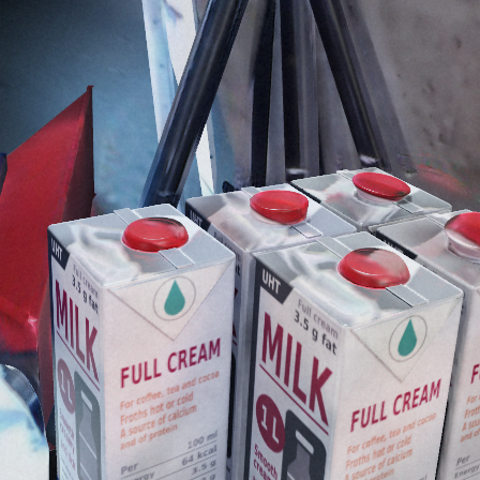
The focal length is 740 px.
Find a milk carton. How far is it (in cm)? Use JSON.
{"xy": [118, 410], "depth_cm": 34.4}
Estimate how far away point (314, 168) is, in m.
0.587
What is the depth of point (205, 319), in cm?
35.7
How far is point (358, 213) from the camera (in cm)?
41.5
